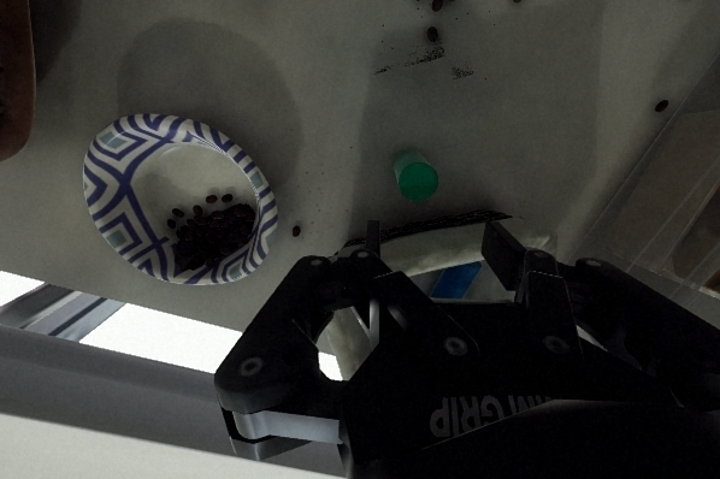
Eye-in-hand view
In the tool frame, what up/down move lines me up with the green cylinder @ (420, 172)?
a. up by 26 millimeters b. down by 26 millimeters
a.
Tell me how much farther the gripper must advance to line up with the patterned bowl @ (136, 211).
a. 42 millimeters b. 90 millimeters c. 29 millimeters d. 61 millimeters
b.
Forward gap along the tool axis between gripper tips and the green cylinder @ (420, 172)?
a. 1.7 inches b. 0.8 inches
a.
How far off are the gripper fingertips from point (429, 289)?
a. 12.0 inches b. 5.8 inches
b.
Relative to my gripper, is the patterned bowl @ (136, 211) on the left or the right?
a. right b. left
b.
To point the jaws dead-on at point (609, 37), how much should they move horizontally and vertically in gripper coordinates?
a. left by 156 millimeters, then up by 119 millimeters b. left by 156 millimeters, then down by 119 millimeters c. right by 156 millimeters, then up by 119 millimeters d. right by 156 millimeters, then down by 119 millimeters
c.
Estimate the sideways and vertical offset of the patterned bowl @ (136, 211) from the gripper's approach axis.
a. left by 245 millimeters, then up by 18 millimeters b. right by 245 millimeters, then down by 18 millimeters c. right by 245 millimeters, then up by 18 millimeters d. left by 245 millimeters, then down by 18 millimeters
d.
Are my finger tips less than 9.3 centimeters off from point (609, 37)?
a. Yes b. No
b.
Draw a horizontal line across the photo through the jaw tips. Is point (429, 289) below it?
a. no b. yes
b.
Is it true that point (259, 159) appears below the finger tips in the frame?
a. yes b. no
b.
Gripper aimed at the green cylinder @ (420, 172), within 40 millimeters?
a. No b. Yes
b.
